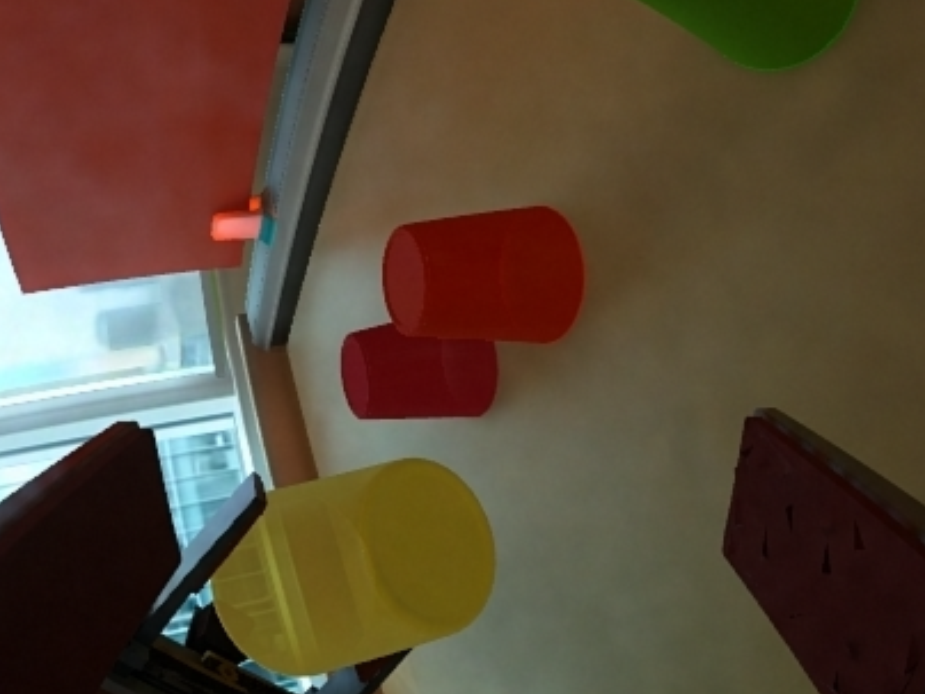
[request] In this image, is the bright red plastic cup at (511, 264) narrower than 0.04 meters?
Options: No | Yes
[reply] No
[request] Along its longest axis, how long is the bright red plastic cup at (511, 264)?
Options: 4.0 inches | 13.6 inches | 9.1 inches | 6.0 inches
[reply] 4.0 inches
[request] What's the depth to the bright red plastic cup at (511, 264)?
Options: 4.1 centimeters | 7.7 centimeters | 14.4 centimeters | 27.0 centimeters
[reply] 27.0 centimeters
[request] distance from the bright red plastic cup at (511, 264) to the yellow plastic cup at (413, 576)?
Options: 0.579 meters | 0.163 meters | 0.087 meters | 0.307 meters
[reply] 0.163 meters
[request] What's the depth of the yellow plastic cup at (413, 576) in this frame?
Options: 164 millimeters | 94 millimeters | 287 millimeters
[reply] 164 millimeters
